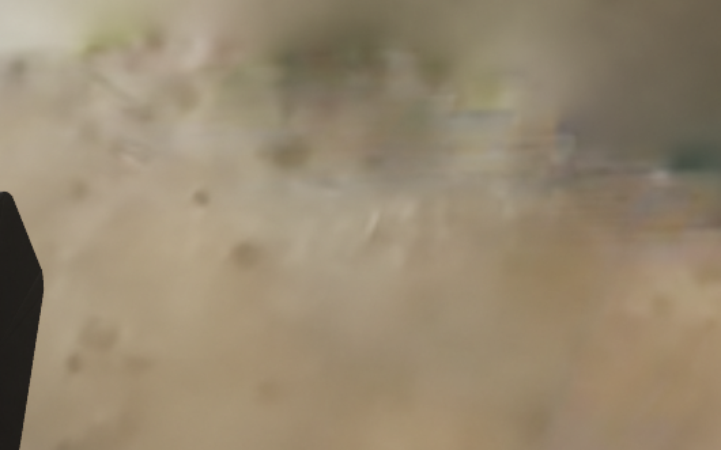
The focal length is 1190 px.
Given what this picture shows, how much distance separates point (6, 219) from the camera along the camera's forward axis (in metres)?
0.12

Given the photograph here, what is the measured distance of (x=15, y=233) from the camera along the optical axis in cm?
11.9

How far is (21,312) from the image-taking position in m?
0.12

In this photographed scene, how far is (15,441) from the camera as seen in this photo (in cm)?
12.0
